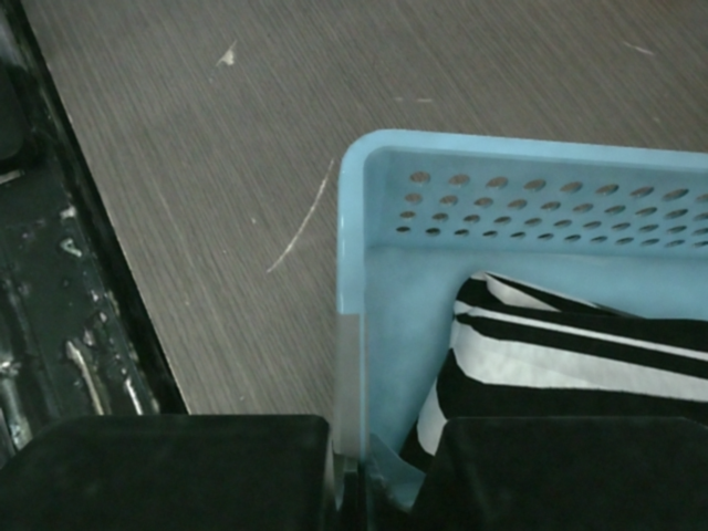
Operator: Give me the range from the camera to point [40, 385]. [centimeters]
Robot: 17.6
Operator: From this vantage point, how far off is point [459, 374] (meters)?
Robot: 0.153
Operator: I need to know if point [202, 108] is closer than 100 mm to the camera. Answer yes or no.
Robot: no
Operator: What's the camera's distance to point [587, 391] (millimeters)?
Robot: 149
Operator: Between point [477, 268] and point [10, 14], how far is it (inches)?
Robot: 14.0
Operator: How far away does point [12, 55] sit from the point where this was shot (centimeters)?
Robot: 22.3
